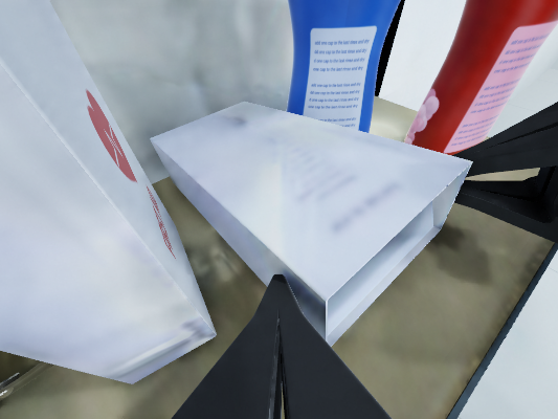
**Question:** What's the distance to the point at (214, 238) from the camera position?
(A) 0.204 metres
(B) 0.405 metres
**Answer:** (A) 0.204 metres

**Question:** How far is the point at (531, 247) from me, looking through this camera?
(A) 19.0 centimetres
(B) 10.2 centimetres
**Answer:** (A) 19.0 centimetres

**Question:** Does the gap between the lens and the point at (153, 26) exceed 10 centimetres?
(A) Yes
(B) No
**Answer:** (A) Yes

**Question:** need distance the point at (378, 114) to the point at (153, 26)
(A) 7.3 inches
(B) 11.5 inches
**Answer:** (B) 11.5 inches

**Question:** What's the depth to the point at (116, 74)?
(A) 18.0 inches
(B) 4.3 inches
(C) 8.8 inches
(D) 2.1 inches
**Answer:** (C) 8.8 inches

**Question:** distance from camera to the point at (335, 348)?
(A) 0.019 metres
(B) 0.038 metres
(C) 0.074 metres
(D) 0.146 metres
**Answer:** (D) 0.146 metres

